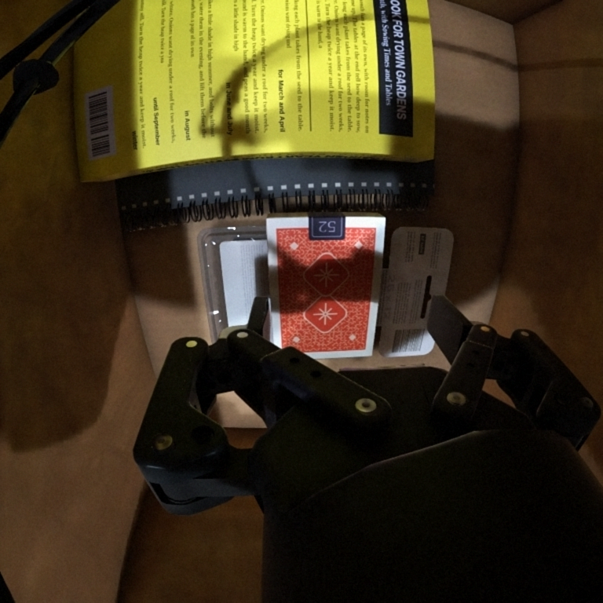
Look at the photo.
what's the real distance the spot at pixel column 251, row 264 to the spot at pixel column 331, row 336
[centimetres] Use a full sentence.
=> The actual distance between the spot at pixel column 251, row 264 and the spot at pixel column 331, row 336 is close to 6.8 cm.
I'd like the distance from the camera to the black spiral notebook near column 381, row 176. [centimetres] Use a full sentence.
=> From the lens, the black spiral notebook near column 381, row 176 is about 18.4 cm away.
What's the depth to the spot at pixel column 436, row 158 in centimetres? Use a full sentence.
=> Seen from the camera, the spot at pixel column 436, row 158 lies at a depth of 19.1 cm.
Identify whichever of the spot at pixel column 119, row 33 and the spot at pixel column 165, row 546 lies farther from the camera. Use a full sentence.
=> From the camera's viewpoint, the farther of the spot at pixel column 119, row 33 and the spot at pixel column 165, row 546 is the spot at pixel column 165, row 546.
